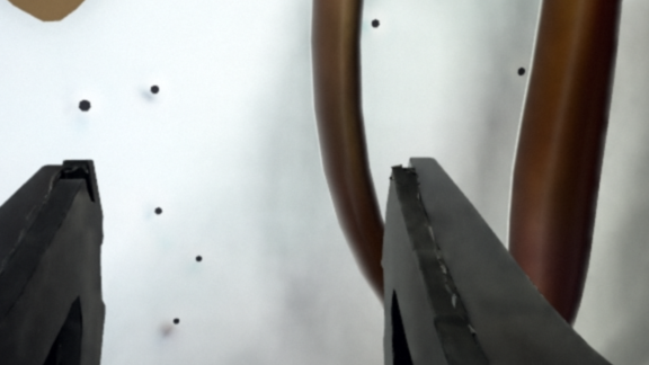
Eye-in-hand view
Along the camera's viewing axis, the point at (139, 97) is 18.0cm out.
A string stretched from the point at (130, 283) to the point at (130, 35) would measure 5.0cm.
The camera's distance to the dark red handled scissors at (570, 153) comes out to 15.3cm.
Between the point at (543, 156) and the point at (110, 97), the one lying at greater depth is the point at (110, 97).
